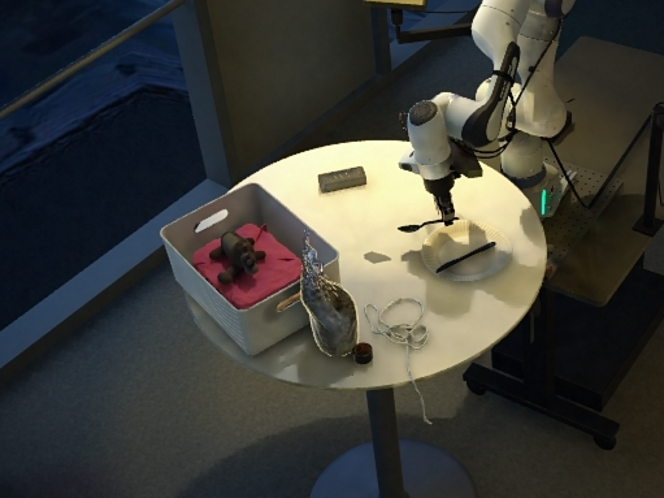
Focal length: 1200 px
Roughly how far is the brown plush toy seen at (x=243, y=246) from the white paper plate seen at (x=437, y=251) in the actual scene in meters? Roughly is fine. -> around 0.5 meters
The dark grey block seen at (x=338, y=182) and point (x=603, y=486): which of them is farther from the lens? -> point (x=603, y=486)
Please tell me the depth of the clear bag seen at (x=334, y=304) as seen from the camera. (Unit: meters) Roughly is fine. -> around 2.7 meters
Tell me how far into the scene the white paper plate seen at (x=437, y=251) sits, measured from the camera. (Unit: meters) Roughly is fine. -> around 3.0 meters
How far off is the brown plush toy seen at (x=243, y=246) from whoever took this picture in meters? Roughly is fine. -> around 2.9 meters
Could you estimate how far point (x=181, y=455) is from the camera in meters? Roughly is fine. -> around 4.0 meters
